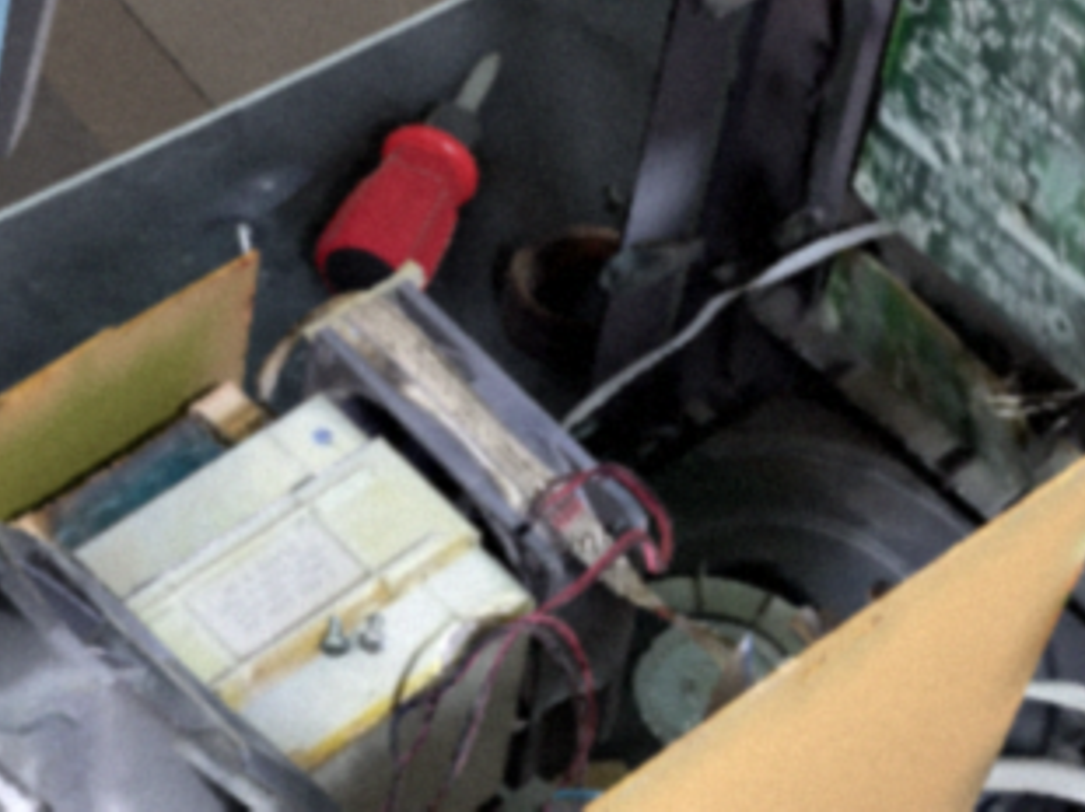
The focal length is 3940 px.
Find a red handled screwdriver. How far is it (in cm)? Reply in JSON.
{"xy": [418, 190], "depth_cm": 101.3}
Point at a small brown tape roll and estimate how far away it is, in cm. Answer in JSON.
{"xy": [568, 260], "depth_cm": 102.6}
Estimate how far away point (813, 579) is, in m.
0.894
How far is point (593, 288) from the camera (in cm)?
103.2
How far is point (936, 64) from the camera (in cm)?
84.7
